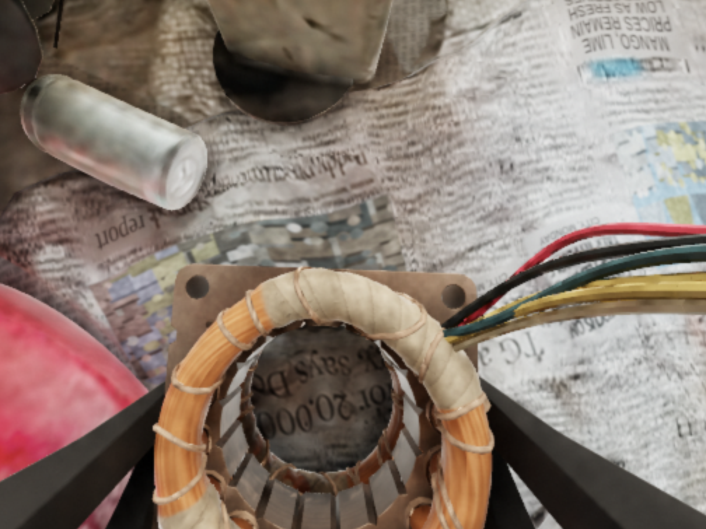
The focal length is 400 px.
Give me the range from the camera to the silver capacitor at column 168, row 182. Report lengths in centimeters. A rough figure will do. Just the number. 12
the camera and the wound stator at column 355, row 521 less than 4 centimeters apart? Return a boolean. false
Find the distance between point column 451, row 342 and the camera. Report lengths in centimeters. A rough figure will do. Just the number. 8
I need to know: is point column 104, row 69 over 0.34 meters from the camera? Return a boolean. false
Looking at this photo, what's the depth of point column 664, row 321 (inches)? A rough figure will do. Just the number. 6
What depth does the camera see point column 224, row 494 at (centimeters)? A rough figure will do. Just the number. 9
